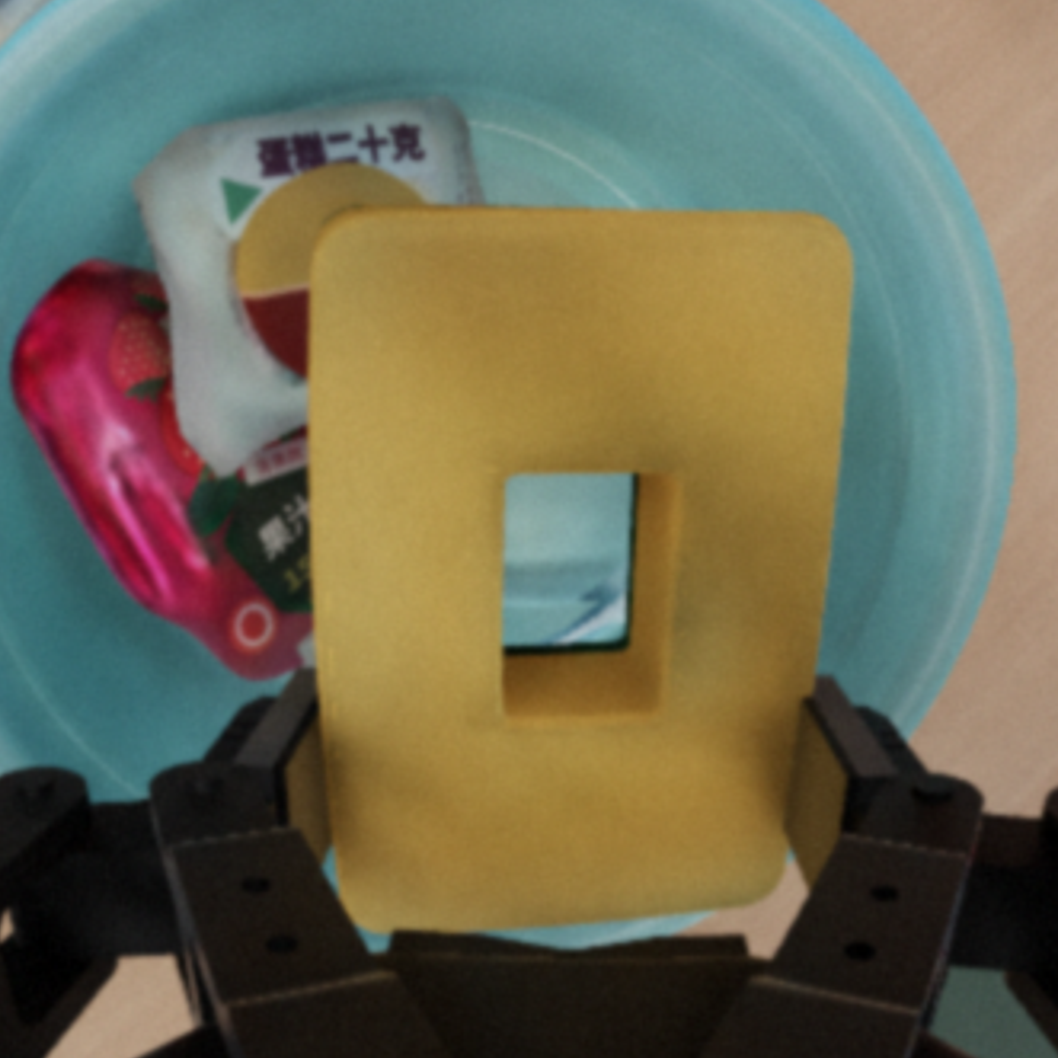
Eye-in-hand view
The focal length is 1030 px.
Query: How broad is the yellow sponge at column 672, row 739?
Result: About 6.6 centimetres
